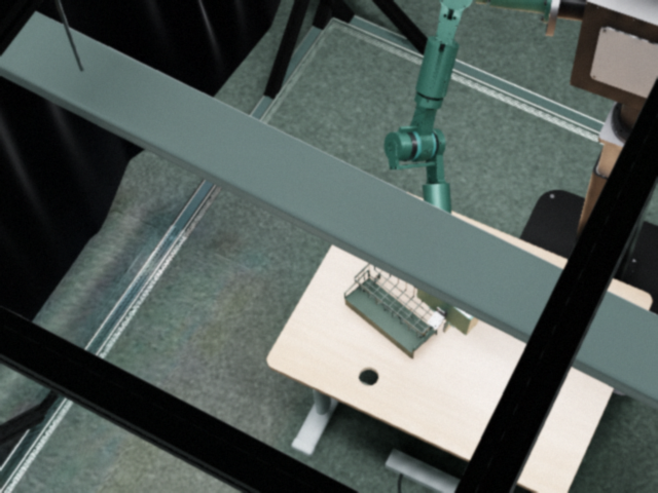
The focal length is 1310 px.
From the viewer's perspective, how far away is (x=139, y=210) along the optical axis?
4.225 m

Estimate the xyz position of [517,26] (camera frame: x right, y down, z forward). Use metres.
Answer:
(0.646, -0.755, 4.488)

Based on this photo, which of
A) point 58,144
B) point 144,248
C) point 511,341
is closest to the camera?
point 511,341

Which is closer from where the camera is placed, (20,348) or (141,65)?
(20,348)

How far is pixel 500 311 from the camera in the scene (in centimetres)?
168.3

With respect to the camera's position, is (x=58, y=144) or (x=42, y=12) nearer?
(x=42, y=12)

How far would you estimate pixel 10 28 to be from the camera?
5.413ft

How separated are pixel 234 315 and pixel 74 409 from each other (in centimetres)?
55.6

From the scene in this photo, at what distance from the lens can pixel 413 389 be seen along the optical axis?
10.477ft

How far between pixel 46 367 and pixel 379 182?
1.818ft

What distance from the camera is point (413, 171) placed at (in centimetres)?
423.7

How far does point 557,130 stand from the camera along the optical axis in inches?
168.44

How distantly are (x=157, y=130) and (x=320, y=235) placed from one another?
280mm

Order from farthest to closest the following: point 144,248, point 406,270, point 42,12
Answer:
1. point 144,248
2. point 42,12
3. point 406,270

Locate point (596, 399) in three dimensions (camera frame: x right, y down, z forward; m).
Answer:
(0.646, 0.368, 3.161)

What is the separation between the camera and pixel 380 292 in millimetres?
3304

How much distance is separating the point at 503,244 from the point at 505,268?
0.115 feet

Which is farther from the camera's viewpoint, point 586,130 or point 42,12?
point 586,130

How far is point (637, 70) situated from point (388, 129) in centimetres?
173.1

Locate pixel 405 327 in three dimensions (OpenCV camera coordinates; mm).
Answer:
(190, 200, 3247)

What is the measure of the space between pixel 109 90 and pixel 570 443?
1.672 meters

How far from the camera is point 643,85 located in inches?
105.28

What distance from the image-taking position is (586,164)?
13.817 feet
